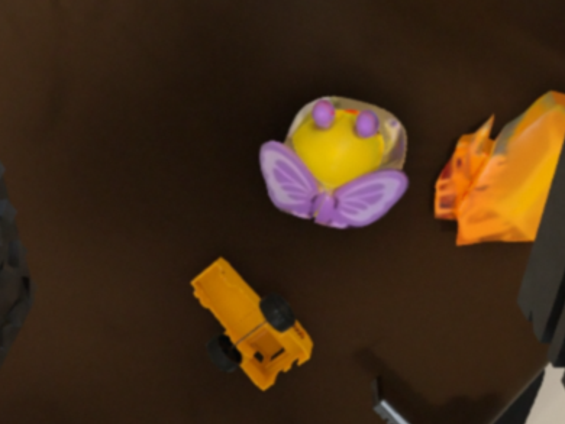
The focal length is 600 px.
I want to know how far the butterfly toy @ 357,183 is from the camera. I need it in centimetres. 25.1
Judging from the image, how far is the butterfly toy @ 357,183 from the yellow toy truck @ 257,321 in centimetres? 10.0
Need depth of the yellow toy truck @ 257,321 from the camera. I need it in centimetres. 30.9
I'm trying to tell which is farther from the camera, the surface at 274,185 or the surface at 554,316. surface at 274,185
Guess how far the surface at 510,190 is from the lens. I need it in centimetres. 27.5
